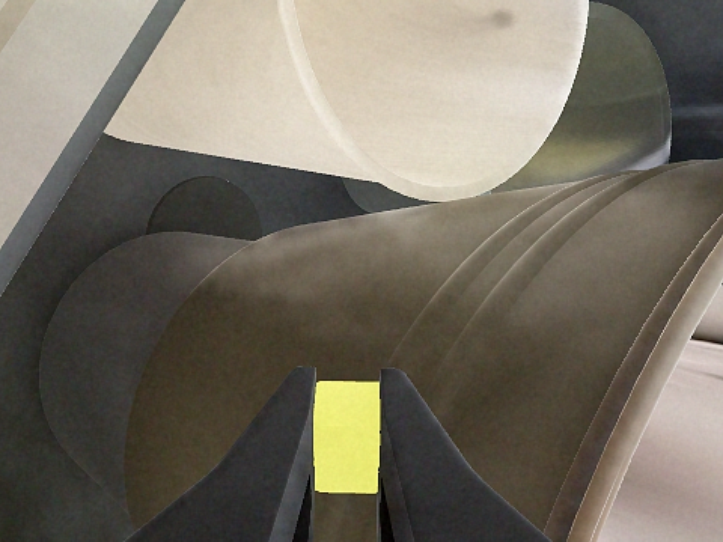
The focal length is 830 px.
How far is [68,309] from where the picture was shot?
1.582 feet

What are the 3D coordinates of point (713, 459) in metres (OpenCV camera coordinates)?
(0.101, 0.054, 0.239)

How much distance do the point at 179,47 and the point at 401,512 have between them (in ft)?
0.94

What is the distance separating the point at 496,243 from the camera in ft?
0.77

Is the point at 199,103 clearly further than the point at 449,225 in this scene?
Yes

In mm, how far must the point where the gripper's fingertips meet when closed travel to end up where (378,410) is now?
9

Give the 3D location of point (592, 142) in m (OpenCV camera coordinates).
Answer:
(0.165, -0.092, 0.593)

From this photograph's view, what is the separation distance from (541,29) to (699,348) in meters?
0.18

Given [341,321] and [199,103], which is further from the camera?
[199,103]

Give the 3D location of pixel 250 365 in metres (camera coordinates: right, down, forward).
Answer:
(-0.038, 0.032, 0.282)

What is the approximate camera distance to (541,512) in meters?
0.16

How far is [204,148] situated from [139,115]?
1.48 inches

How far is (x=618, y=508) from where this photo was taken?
243 millimetres

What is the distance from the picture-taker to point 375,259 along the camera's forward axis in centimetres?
27.5

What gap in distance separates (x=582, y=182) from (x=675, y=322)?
4.53 inches

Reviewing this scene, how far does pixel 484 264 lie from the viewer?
0.23 metres

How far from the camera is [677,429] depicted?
0.25 metres

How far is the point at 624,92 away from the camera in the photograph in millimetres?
562

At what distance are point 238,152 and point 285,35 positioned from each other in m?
0.12

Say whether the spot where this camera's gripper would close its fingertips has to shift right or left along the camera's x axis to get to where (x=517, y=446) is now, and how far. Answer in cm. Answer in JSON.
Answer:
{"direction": "right", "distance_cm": 3.4}

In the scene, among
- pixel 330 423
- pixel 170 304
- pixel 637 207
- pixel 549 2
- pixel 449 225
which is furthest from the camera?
pixel 170 304

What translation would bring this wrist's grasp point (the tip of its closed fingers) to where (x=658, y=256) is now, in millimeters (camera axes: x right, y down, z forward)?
(67, -22, 64)

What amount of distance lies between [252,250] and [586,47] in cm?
29.2

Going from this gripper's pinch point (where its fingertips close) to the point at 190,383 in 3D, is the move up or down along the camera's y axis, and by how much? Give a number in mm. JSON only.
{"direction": "down", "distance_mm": 24}

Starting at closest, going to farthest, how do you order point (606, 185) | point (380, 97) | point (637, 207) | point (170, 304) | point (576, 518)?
point (576, 518) → point (637, 207) → point (606, 185) → point (170, 304) → point (380, 97)

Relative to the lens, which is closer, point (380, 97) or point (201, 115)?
point (201, 115)

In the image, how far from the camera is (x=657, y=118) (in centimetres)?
55.9
